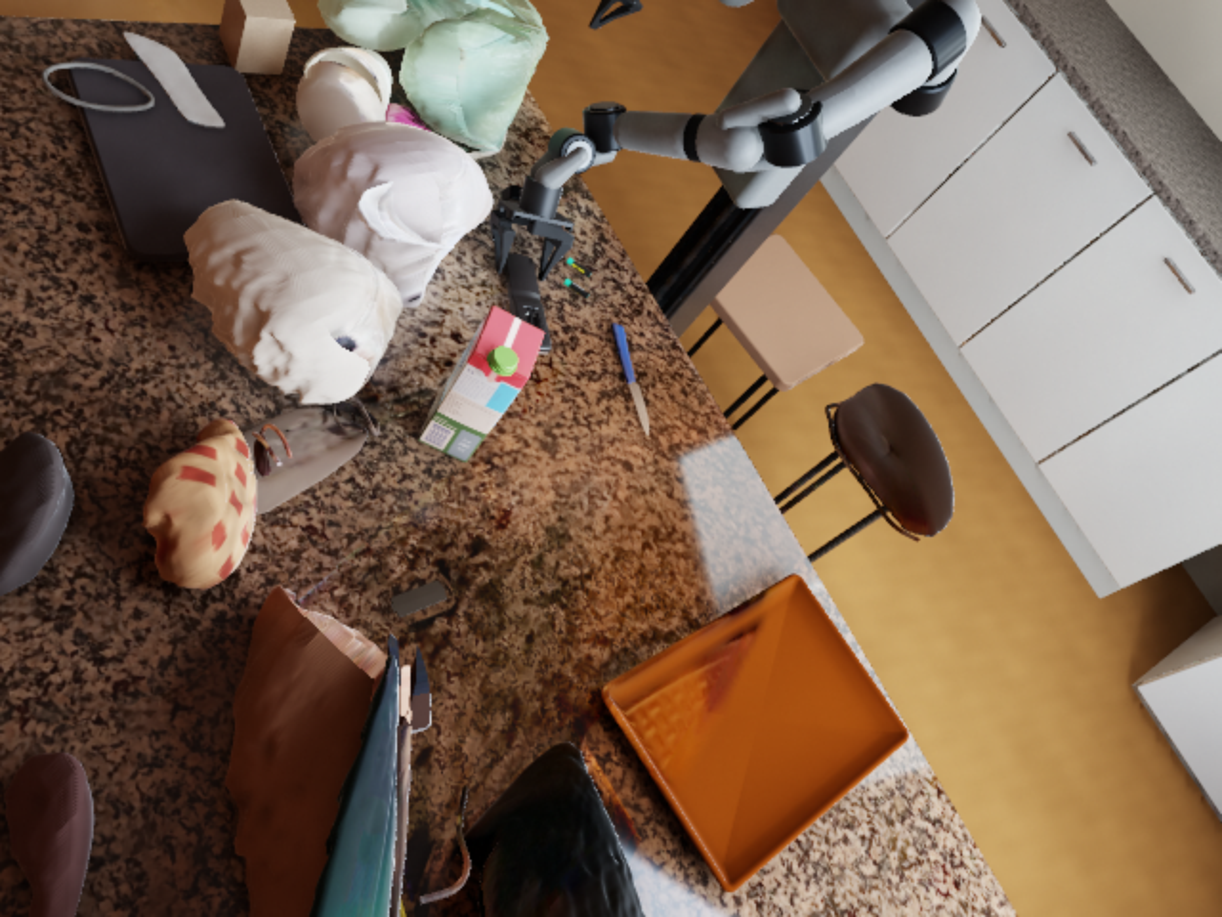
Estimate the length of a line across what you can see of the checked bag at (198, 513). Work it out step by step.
Physical span ≈ 18.1 cm
Edges: (166, 580), (240, 429)
Span in the image = √((240 − 166)² + (580 − 429)²) = 168 px
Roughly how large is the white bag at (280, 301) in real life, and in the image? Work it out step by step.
Physical span ≈ 24.7 cm
Edges: (187, 250), (381, 356)
Span in the image = √((381 − 187)² + (356 − 250)²) = 221 px
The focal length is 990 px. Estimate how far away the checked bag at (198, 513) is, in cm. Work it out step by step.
Depth = focal length × physical span / span in the image = 990 × 18.1 / 168 = 106.7 cm
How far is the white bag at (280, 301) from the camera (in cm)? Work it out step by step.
Depth = focal length × physical span / span in the image = 990 × 24.7 / 221 = 110.6 cm
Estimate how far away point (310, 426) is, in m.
1.218
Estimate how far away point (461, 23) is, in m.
1.400
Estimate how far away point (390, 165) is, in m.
1.254
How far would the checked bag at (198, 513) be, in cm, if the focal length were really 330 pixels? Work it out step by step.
Depth = focal length × physical span / span in the image = 330 × 18.1 / 168 = 35.6 cm
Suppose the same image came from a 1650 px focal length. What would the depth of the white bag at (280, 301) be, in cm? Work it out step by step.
Depth = focal length × physical span / span in the image = 1650 × 24.7 / 221 = 184.4 cm
